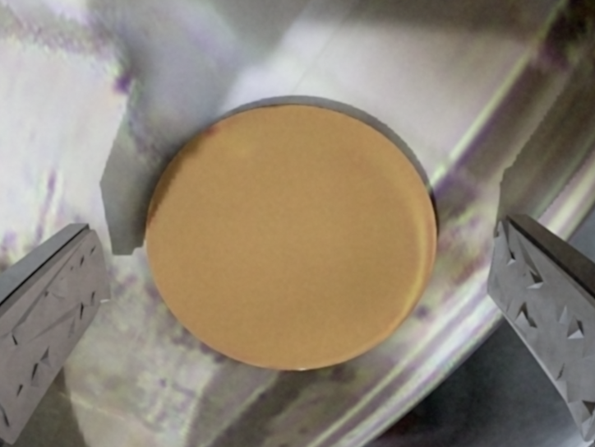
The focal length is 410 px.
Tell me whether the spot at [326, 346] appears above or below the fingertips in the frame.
below
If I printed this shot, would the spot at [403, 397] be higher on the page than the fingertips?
no
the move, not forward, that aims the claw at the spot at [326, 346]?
right by 7 millimeters / down by 24 millimeters
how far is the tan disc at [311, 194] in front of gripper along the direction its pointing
7 millimeters
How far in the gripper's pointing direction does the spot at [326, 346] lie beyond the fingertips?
7 millimeters
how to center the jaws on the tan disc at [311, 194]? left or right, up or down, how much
right by 2 millimeters / up by 10 millimeters
